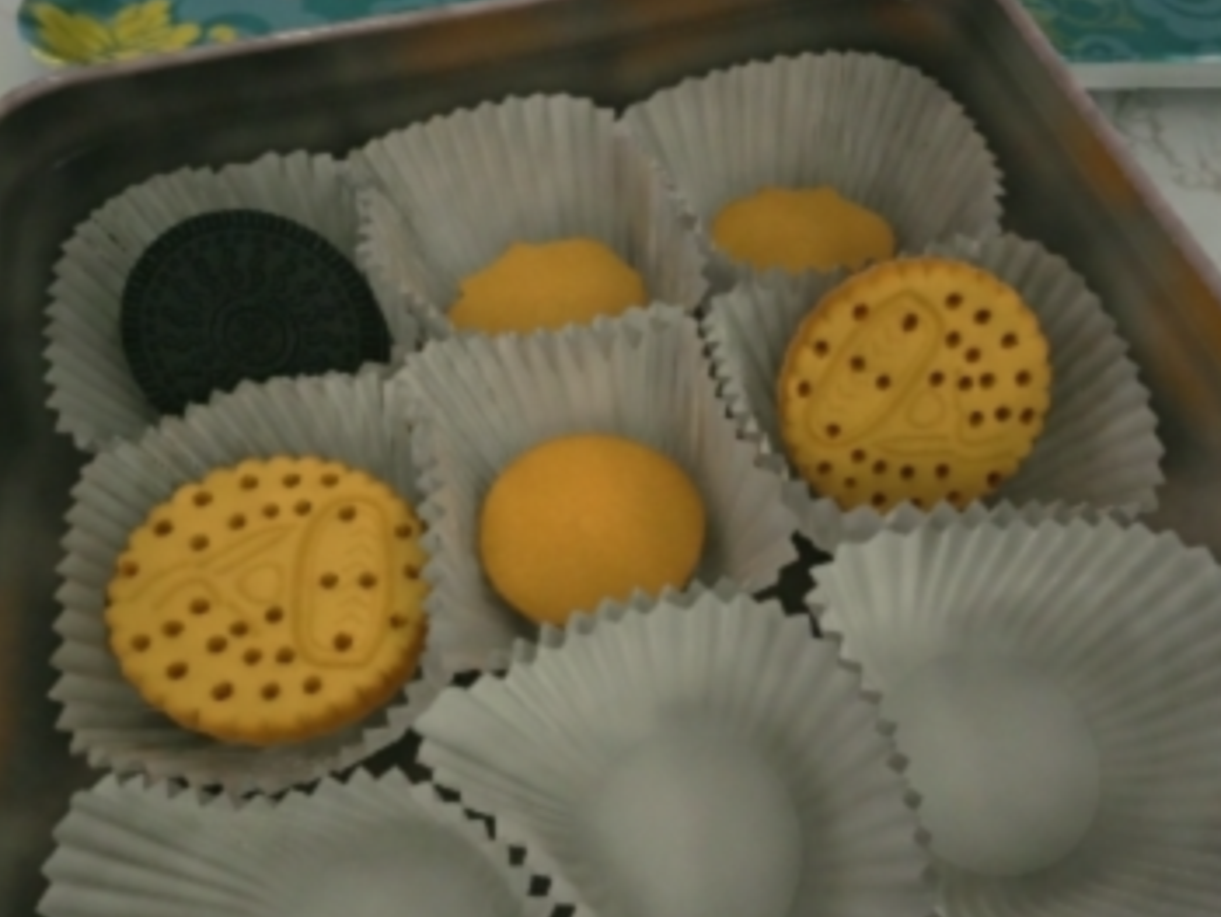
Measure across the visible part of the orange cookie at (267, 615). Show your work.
Actual span ≈ 4.7 cm
Edges: (259, 745), (277, 457)
Apparent span = √((277 − 259)² + (745 − 457)²) = 289 px
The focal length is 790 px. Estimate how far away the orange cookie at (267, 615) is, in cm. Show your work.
Distance = focal length × actual span / apparent span = 790 × 4.7 / 289 = 12.8 cm
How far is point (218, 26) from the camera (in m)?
0.223
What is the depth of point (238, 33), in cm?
22.1
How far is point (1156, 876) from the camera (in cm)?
12.1
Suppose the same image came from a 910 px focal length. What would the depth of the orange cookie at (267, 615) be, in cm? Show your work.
Distance = focal length × actual span / apparent span = 910 × 4.7 / 289 = 14.8 cm
